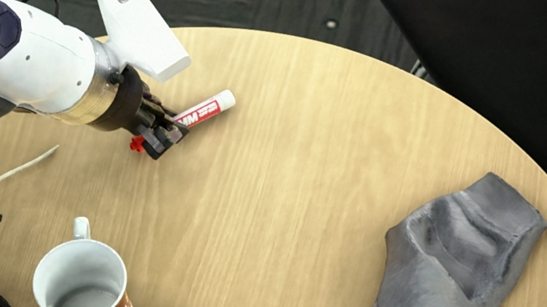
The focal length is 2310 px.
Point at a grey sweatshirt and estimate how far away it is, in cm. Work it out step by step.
Position in the image: (489, 232)
Opposite edges: (385, 239), (537, 239)
Apparent size = 537 − 385 = 152 px
True size ≈ 15.4 cm
Depth = focal length × true size / apparent size = 2310 × 15.4 / 152 = 234.0 cm
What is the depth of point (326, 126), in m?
2.43
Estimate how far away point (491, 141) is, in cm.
240.8
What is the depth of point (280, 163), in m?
2.41
